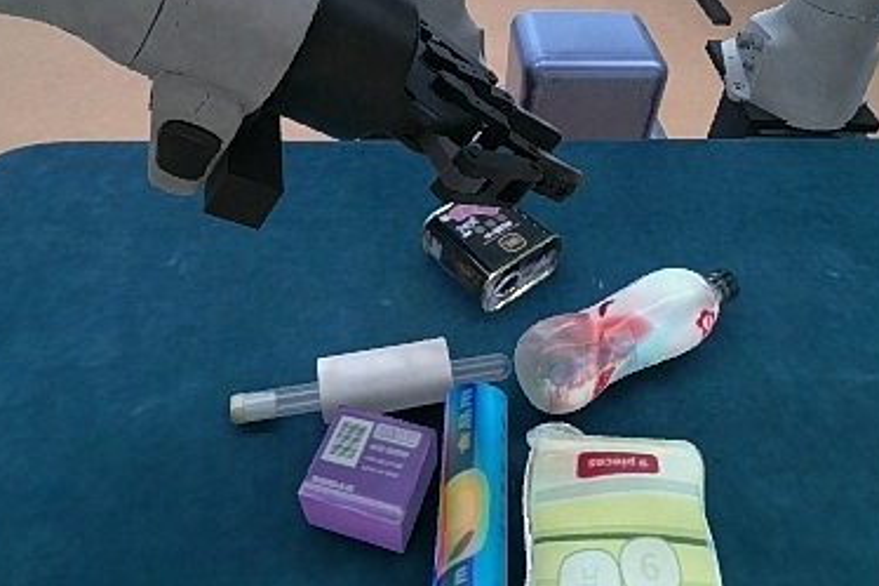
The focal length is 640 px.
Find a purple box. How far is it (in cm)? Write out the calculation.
Pixel: (384, 493)
Edges: (315, 457), (424, 494)
Size in pixels = √((424 - 315)² + (494 - 457)²) = 115 px
Actual size ≈ 7.7 cm
Distance = focal length · actual size / size in pixels = 640 · 7.7 / 115 = 42.9 cm
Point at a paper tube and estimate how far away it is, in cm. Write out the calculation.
Pixel: (414, 384)
Edges: (319, 391), (450, 369)
Size in pixels = √((450 - 319)² + (391 - 369)²) = 133 px
Actual size ≈ 9.4 cm
Distance = focal length · actual size / size in pixels = 640 · 9.4 / 133 = 45.2 cm
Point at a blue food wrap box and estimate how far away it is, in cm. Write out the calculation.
Pixel: (478, 467)
Edges: (440, 514), (507, 514)
Size in pixels = 507 - 440 = 67 px
Actual size ≈ 4.3 cm
Distance = focal length · actual size / size in pixels = 640 · 4.3 / 67 = 41.1 cm
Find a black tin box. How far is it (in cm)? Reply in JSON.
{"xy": [511, 260], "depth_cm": 55.0}
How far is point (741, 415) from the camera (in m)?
0.511
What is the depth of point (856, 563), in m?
0.435
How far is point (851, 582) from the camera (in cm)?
42.6
